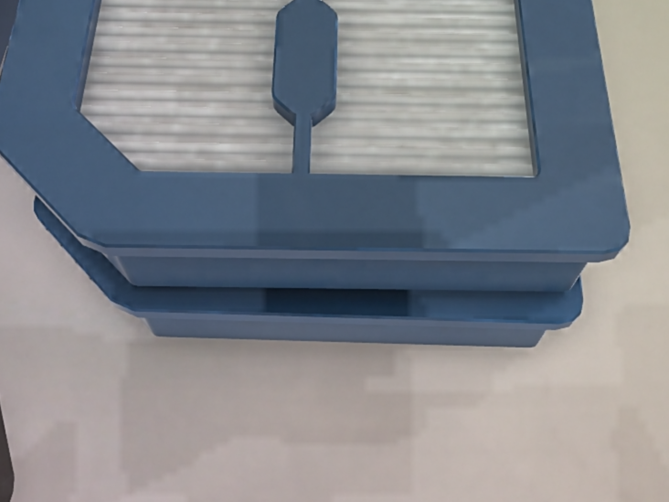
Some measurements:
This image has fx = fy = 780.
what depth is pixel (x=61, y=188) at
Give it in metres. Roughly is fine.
0.10
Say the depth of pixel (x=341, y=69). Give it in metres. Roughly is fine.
0.12
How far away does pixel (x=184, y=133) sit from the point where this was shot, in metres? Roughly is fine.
0.11
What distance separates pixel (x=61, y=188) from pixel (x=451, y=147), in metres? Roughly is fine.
0.05
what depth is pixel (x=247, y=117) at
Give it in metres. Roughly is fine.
0.11
